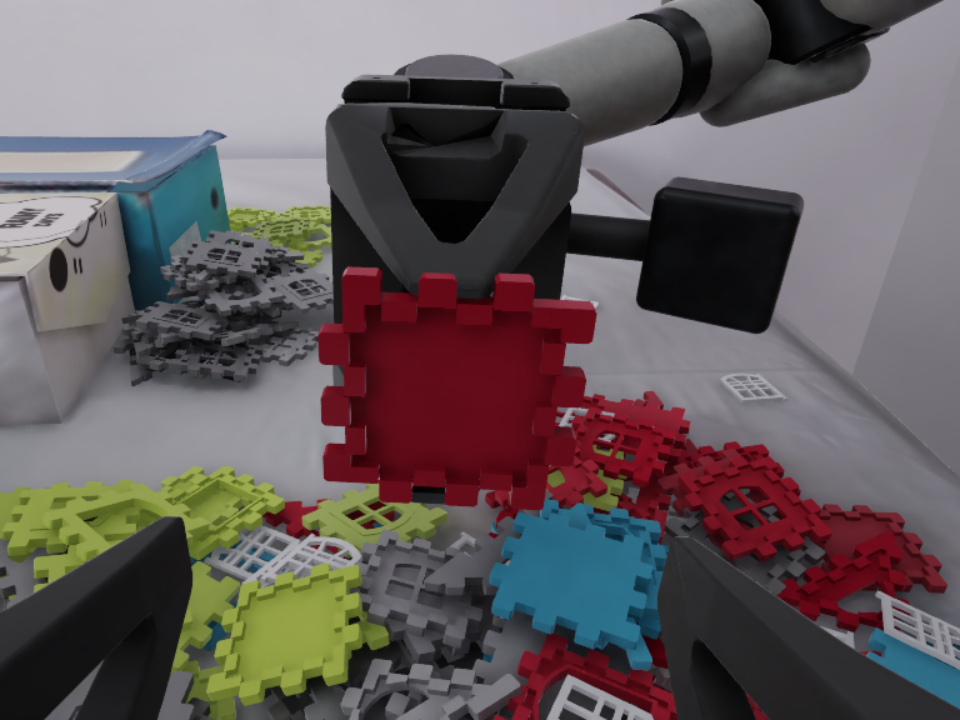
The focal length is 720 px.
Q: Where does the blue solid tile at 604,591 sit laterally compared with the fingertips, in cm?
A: Right 6.1cm
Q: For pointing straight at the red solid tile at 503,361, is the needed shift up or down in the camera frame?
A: Up
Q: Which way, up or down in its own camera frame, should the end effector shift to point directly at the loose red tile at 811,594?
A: Down
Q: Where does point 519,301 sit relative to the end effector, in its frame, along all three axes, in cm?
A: Right 1.7cm / up 2.7cm / forward 4.0cm
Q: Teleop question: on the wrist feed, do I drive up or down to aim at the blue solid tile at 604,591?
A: Down
